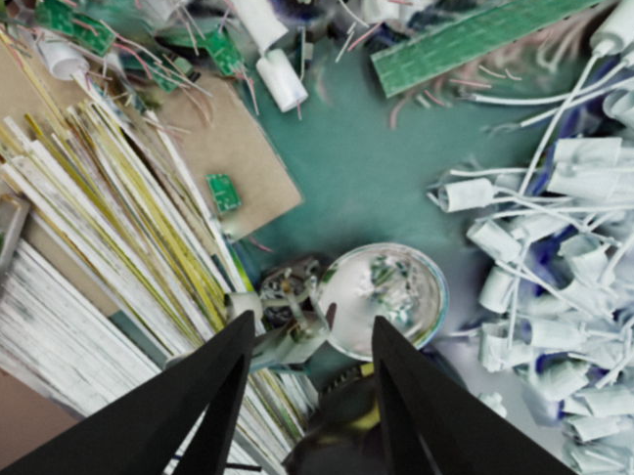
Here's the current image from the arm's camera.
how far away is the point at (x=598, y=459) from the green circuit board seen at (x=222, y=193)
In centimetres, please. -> 56.3
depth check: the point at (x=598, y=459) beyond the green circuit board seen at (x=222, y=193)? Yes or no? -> yes
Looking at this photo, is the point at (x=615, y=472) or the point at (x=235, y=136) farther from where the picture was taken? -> point at (x=615, y=472)
